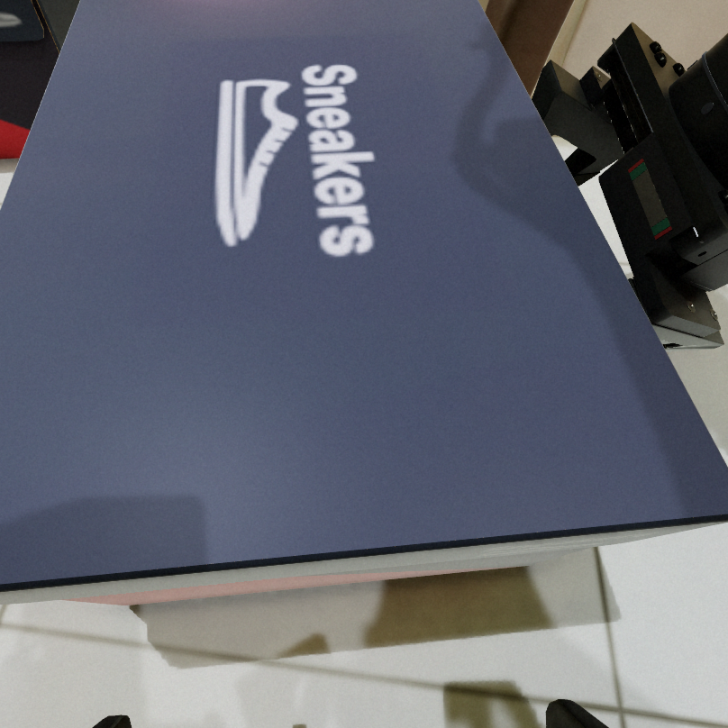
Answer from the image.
i need the depth for point 523,342
~12.3 centimetres

Estimate the distance that separates point 403,327 and point 368,457.
~4.5 centimetres

How far does the camera sit from point 263,14?
~23.8 centimetres

Say how far point 421,58 is from point 263,448.
~21.2 centimetres

does point 434,493 exceed 20 centimetres in distance from the camera
no

